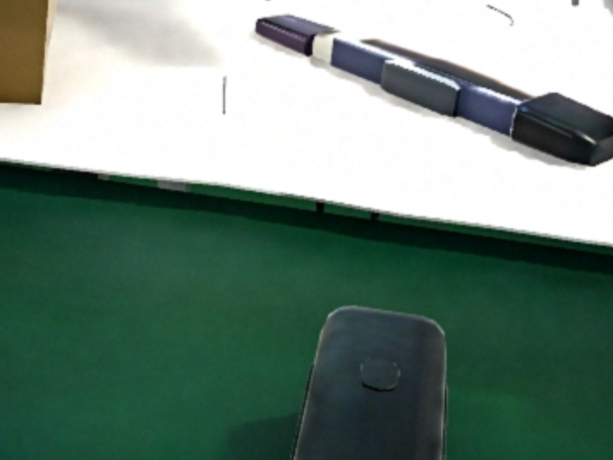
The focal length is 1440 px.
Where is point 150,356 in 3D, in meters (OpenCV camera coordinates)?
(-0.043, 0.034, 0.394)

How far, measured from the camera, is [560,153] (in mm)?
525

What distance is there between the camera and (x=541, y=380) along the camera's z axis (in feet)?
1.327

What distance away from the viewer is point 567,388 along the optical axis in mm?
402

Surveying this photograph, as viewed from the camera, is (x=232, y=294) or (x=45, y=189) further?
(x=45, y=189)

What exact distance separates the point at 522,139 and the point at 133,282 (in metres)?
0.174

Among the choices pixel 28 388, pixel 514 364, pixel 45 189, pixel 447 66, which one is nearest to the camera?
pixel 28 388

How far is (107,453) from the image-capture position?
1.152 ft

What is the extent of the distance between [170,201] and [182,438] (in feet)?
0.460

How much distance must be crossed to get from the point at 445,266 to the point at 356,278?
0.032m

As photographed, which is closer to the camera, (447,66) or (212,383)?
(212,383)

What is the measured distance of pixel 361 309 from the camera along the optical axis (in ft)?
1.182

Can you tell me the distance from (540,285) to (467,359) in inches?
2.27

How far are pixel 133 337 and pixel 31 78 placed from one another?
154 mm

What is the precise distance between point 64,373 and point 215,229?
0.335 ft

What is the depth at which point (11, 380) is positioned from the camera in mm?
376

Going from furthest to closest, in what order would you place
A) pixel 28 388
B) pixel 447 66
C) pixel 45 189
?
pixel 447 66 > pixel 45 189 > pixel 28 388

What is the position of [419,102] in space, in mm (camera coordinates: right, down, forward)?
(44, -50, 563)

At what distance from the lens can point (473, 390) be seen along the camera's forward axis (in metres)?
0.396

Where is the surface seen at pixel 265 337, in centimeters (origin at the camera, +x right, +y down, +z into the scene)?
(-1.2, 3.0, 41.0)

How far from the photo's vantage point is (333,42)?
592 mm

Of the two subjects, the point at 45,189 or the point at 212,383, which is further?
the point at 45,189

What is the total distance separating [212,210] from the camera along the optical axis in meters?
0.483
